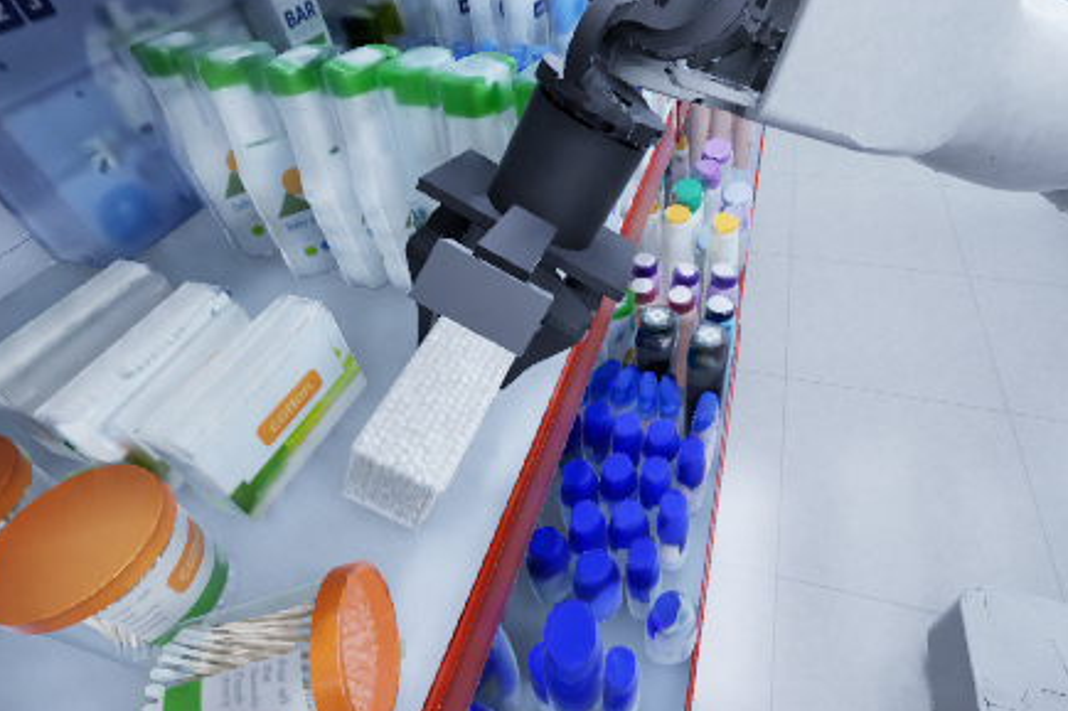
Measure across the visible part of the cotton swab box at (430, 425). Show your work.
True span ≈ 4.5 cm
Opposite edges: (381, 399), (467, 445)
Span in the image = √((467 - 381)² + (445 - 399)²) = 98 px
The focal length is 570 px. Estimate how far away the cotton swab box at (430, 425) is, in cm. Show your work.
Distance = focal length × true span / span in the image = 570 × 4.5 / 98 = 26.2 cm
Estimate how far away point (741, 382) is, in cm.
172.1
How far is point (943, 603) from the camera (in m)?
1.246
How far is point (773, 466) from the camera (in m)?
1.512
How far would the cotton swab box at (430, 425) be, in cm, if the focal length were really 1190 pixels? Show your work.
Distance = focal length × true span / span in the image = 1190 × 4.5 / 98 = 54.6 cm
